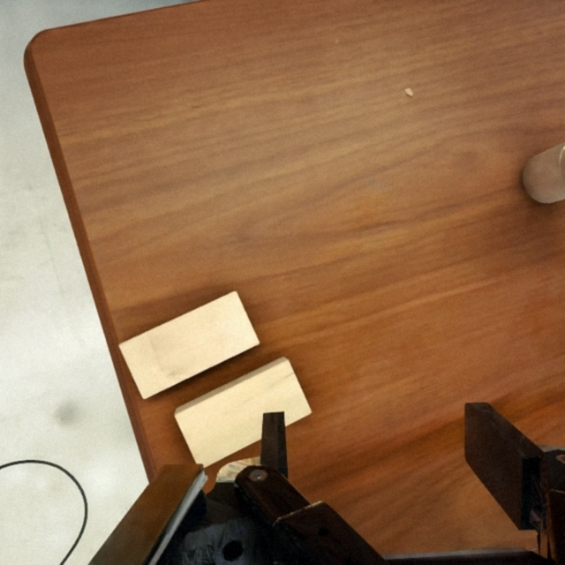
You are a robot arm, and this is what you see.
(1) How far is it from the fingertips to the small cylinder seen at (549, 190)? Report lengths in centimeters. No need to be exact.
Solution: 18 cm
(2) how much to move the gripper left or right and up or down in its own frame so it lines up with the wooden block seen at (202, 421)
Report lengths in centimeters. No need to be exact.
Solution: 7 cm to the left, 2 cm down
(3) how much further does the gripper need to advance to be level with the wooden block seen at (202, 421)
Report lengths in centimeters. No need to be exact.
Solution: 5 cm
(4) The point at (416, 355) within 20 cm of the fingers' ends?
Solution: yes
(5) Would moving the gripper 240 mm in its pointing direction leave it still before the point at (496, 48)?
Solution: no
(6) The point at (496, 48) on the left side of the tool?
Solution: no
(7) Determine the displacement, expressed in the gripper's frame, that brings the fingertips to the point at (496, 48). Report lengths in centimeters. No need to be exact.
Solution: 9 cm to the right, 17 cm up, 13 cm forward
